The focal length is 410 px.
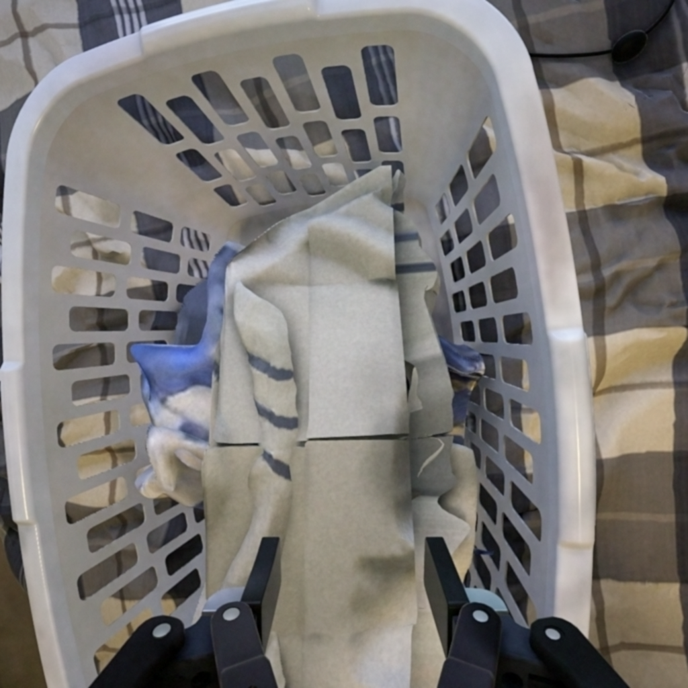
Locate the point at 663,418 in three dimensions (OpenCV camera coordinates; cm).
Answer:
(34.1, 8.0, 44.0)

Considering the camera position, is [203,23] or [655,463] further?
[655,463]

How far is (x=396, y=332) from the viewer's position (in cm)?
28.1

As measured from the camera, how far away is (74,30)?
0.56m

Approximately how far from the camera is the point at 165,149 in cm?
38.6

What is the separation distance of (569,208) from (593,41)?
168 millimetres

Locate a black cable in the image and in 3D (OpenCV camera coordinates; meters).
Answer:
(635, 46), at (0.292, -0.298, 0.412)

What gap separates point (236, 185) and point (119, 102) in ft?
0.82

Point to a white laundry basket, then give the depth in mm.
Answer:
(467,60), 262 mm

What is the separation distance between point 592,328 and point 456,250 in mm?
173

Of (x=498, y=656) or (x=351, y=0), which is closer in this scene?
(x=498, y=656)

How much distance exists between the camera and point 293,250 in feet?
1.01

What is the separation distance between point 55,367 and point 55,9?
486mm

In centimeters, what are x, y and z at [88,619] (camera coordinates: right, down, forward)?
(-22.0, 23.7, 35.5)

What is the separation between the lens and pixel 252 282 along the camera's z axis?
290mm

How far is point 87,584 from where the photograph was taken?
1.956ft

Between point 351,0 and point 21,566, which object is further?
point 21,566

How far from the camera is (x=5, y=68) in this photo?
0.57 meters

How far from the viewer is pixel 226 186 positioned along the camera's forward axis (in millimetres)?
526
